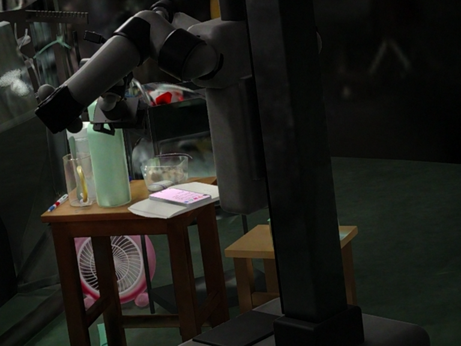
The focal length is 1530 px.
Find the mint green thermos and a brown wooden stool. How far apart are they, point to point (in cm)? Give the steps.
Mint green thermos: at (114, 178), depth ≈ 361.0 cm
Brown wooden stool: at (63, 233), depth ≈ 364.5 cm
Difference in the image plane ≈ 18.3 cm
Depth difference = 364.5 - 361.0 = 3.5 cm
Total distance = √(difference in the image plane² + depth difference²) = √(18.3² + 3.5²) = 18.6 cm
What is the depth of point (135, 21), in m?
3.142
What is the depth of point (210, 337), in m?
3.456
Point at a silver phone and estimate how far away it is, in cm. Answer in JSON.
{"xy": [198, 198], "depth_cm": 354.2}
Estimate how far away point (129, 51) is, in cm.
310.7
